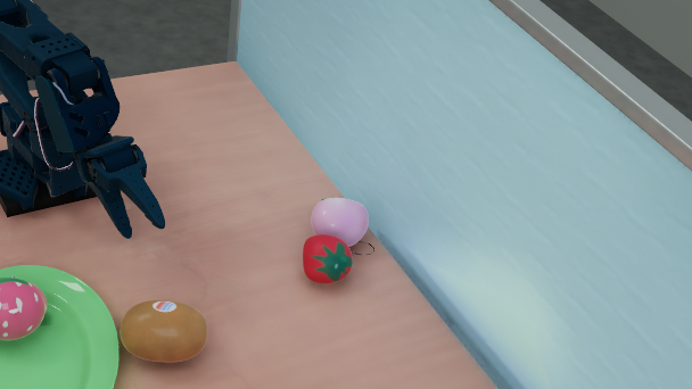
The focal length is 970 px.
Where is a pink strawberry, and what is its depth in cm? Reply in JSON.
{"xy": [10, 299], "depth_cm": 84.9}
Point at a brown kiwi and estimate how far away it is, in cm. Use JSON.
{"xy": [171, 321], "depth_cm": 87.0}
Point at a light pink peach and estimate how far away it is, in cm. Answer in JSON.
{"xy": [348, 212], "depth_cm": 103.9}
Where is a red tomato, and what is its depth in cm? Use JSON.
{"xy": [322, 258], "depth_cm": 99.3}
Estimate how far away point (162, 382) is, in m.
0.88
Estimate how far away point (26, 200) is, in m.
1.01
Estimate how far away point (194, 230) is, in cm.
104.8
